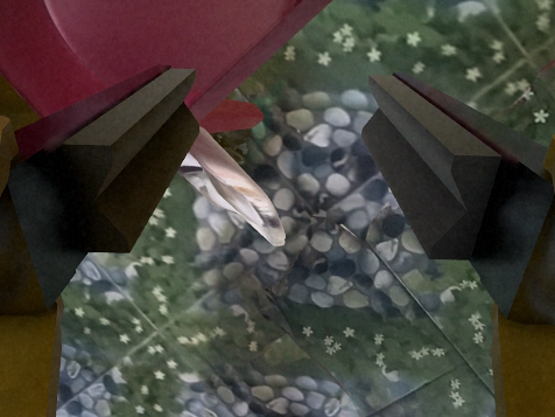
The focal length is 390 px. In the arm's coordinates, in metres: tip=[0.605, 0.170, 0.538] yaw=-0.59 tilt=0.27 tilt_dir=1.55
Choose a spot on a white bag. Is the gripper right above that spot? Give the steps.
White bag: pixel (220, 172)
Going straight down, the gripper lands at: (328, 99)
Gap right in the picture ≈ -0.077 m
Gap up in the picture ≈ -0.063 m
Picture right, in the arm's axes = (cos(yaw), sin(yaw)) = (cos(-0.59), sin(-0.59)) = (0.831, -0.556)
Picture up, in the arm's axes = (-sin(yaw), cos(yaw)) = (0.556, 0.831)
Move = gap right × picture right + gap up × picture up = -0.077 × (0.831, -0.556) + (-0.063) × (0.556, 0.831) = (-0.099, -0.010) m
Target = tip + move = (0.605, 0.170) + (-0.099, -0.010) = (0.506, 0.160) m
Distance to move = √((-0.099)² + (-0.010)²) = 0.100 m
Lined up (within 0.02 m)? 0.100 ≥ 0.02, so no
